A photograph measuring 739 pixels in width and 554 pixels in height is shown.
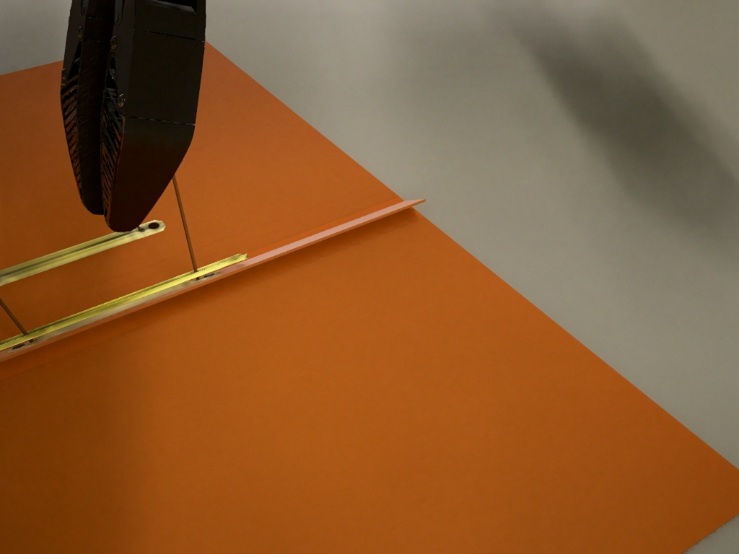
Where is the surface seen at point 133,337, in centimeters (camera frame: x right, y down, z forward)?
(-10.6, 2.7, 43.1)

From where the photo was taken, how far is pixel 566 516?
361mm

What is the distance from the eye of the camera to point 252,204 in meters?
0.52

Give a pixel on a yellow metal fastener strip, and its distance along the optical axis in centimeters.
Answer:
(189, 275), 44.5 centimeters

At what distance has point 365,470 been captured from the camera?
1.231ft

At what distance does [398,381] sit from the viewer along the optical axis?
414mm

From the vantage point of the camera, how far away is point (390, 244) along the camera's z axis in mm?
491

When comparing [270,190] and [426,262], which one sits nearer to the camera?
[426,262]

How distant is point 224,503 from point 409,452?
0.07 meters

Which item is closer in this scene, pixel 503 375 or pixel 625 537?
pixel 625 537

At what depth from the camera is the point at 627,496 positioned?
1.211ft

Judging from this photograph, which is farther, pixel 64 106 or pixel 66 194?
pixel 66 194

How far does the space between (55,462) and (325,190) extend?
0.22 meters

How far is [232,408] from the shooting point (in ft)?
1.31

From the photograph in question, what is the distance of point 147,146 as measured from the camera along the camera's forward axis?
348mm

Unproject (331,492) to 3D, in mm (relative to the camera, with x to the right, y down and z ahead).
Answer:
(-14, 82, 367)

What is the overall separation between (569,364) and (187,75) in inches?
8.09

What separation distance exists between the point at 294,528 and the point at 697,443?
16.7 cm
